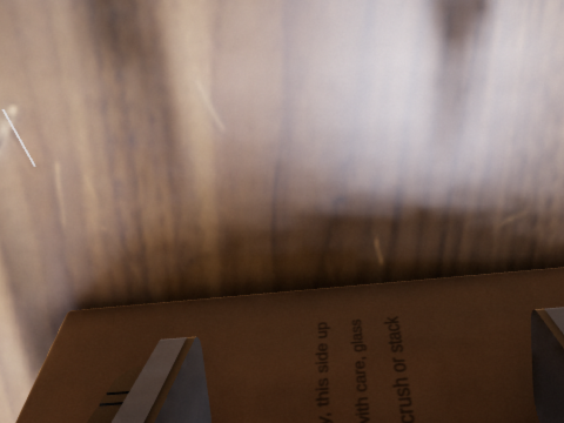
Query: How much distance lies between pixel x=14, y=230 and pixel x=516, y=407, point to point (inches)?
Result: roughly 5.3 inches
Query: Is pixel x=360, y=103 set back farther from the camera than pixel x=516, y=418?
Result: yes
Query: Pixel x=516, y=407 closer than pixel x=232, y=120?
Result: yes
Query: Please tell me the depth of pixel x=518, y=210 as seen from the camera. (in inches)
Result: roughly 8.4 inches
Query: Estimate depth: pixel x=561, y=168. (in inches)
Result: roughly 8.1 inches
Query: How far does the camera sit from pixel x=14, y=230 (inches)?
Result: roughly 8.7 inches
